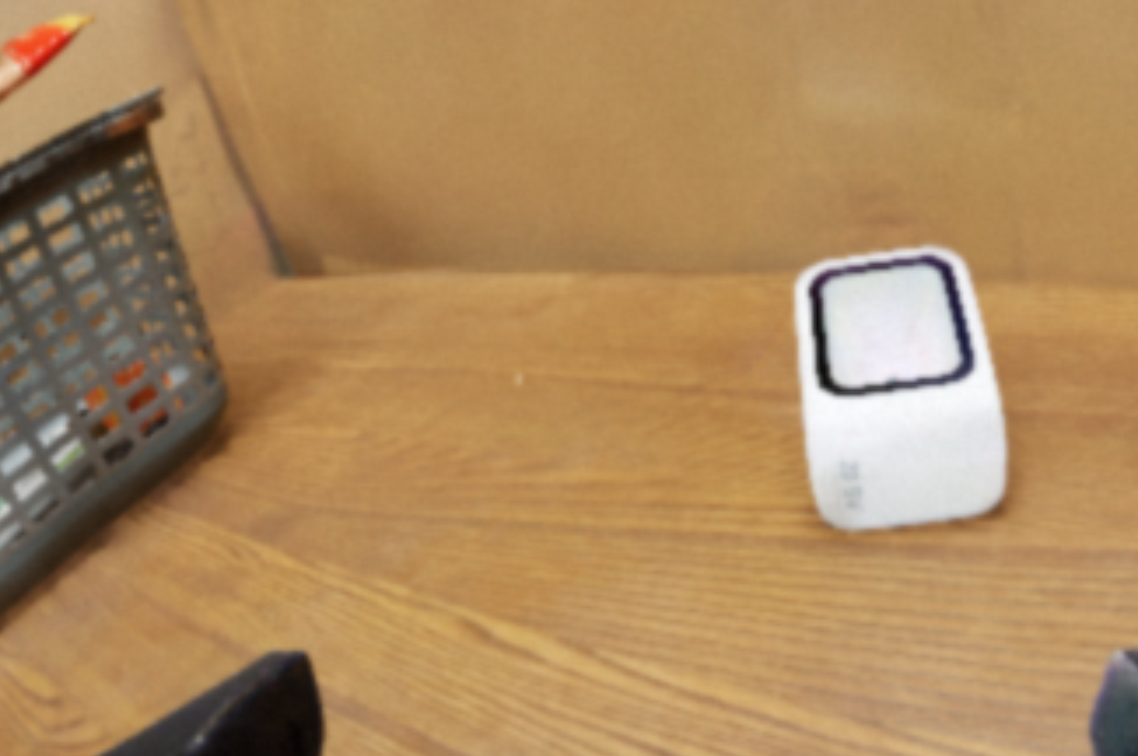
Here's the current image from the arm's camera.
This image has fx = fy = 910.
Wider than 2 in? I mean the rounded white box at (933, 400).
Yes

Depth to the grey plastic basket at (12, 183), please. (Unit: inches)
18.5 in

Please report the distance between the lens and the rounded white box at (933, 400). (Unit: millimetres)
391 mm

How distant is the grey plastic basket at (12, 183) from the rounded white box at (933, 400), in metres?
0.564 m

